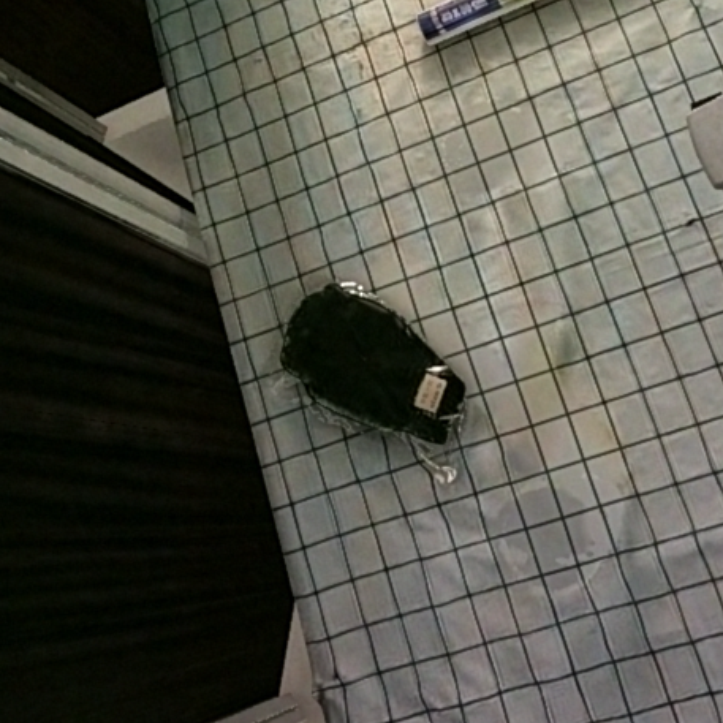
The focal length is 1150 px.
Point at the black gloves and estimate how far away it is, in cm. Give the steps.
Position in the image: (413, 389)
Opposite edges: (280, 325), (466, 413)
Apparent span = √((466 − 280)² + (413 − 325)²) = 206 px
Physical span ≈ 23.1 cm
Depth = focal length × physical span / apparent span = 1150 × 23.1 / 206 = 129.0 cm
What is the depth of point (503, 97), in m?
1.258
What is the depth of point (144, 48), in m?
2.067
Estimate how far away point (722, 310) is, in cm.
113.3
